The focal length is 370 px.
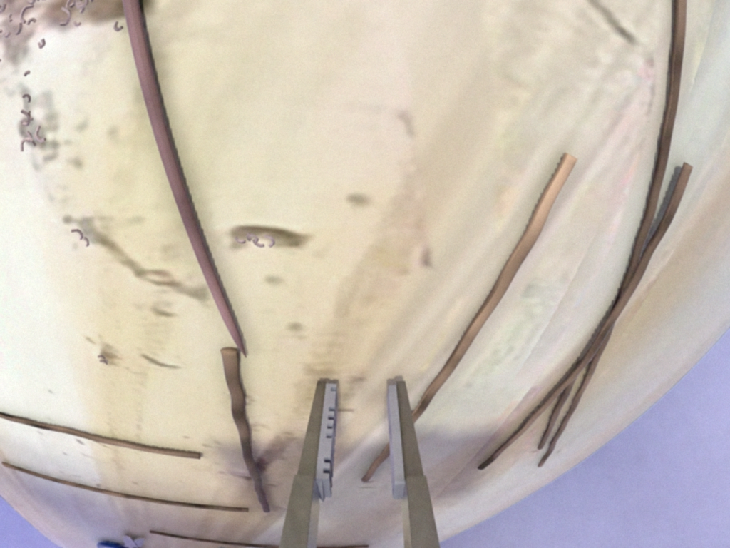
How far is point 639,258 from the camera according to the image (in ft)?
0.417

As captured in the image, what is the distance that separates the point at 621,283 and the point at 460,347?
0.080m

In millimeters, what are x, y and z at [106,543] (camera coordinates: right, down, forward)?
(-335, 349, 313)

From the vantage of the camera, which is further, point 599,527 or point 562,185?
point 599,527

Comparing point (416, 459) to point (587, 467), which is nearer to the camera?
point (416, 459)

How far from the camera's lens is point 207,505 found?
0.223 metres

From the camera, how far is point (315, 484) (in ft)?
0.317

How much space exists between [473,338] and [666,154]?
0.102m

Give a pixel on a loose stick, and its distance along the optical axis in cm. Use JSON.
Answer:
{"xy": [233, 382], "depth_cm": 13.3}

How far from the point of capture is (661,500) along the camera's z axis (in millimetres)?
220

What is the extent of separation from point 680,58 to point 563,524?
0.421 metres

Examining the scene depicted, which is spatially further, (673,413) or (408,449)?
(673,413)

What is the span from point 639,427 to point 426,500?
12.66 inches

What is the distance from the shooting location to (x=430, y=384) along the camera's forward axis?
15.4 centimetres

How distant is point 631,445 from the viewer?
0.895 ft

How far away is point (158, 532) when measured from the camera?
0.274 meters

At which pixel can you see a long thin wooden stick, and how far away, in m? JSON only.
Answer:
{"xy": [232, 509], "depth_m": 0.227}

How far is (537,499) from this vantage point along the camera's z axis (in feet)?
1.127

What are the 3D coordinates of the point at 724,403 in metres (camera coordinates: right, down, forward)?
(0.309, 0.111, 0.202)
